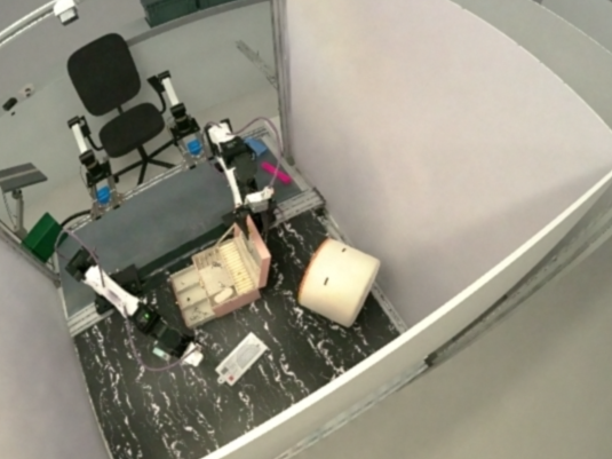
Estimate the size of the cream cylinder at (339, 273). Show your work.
Physical span ≈ 22.6 cm
Opposite edges: (320, 314), (352, 247)
Span in the image = √((352 - 320)² + (314 - 247)²) = 74 px
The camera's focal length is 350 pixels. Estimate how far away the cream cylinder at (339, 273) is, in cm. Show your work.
Distance = focal length · physical span / span in the image = 350 · 22.6 / 74 = 106.9 cm
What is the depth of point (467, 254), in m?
0.762
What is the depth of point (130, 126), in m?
2.036
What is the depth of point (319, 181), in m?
1.384
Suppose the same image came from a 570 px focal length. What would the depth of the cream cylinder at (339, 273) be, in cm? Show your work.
Distance = focal length · physical span / span in the image = 570 · 22.6 / 74 = 174.1 cm
